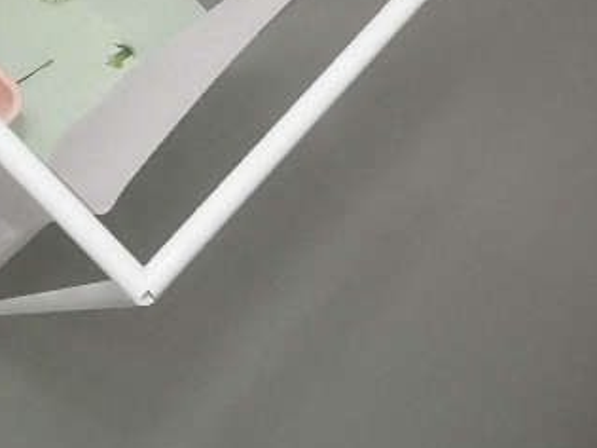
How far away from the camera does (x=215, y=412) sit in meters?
2.45

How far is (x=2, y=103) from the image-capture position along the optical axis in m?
1.47

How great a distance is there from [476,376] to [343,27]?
1034mm

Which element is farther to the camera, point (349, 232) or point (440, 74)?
point (440, 74)

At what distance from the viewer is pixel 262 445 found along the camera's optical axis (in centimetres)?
249.5

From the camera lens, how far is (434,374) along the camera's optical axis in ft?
8.91

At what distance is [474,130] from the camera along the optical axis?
285.1cm

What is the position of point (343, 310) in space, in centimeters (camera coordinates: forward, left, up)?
(262.4, -11.9, -22.7)

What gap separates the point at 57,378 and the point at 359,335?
2.642ft

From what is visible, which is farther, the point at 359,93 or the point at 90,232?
the point at 359,93

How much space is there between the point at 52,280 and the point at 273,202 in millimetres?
616

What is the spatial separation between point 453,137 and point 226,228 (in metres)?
0.75

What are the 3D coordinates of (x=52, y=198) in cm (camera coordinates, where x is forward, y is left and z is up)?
(65.1, 16.7, 1.7)

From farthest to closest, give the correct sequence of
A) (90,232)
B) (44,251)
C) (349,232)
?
(349,232) > (44,251) > (90,232)

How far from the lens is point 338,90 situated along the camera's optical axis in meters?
0.75

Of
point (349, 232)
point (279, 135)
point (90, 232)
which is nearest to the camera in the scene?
point (90, 232)

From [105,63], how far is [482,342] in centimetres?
153.4

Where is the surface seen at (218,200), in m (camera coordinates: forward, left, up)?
(0.701, 0.058, 0.017)

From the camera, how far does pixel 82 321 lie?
7.668 feet

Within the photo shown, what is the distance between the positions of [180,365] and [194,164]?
0.51 metres

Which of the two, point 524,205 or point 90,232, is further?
point 524,205

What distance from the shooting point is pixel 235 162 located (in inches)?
99.94

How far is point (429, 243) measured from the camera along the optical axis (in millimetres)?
2751
